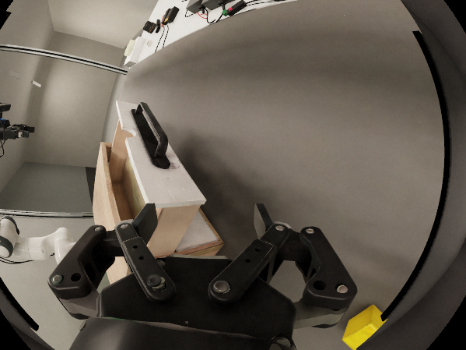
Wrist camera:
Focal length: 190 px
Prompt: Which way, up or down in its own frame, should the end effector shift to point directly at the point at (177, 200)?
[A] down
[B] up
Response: A

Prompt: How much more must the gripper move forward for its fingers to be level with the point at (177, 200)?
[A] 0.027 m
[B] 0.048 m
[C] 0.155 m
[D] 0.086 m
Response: B

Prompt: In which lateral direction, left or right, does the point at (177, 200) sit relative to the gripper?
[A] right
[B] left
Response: B

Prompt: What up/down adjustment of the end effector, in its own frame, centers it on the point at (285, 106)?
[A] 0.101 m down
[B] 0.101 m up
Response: B

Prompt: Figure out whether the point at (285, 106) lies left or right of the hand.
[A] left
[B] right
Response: B

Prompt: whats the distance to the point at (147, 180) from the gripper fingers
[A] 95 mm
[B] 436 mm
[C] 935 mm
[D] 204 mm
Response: A

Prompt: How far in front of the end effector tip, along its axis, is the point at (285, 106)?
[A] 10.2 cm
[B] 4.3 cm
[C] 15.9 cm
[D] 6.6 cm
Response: C

